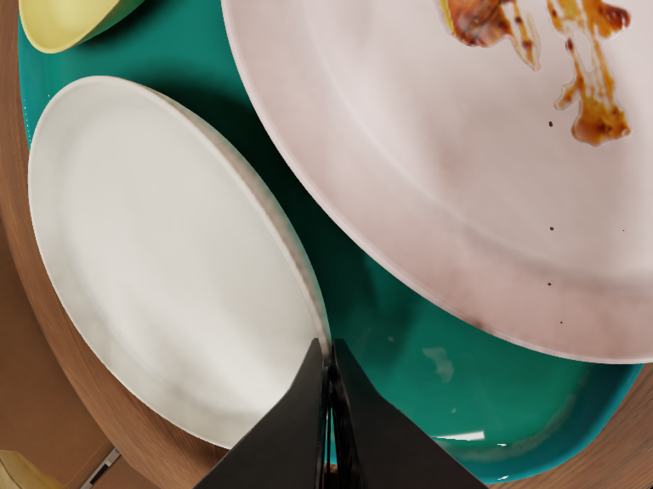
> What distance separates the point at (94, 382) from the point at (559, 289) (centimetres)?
Around 48.3 centimetres, point to point.
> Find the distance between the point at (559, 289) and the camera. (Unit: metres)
The camera is 0.065 metres from the point at (559, 289).
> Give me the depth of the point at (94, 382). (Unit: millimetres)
About 319 millimetres.
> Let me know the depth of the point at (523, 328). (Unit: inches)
I'd say 2.4 inches.
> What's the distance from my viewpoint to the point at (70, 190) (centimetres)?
Estimated at 12.7 centimetres.
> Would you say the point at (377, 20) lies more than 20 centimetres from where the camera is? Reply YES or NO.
NO.
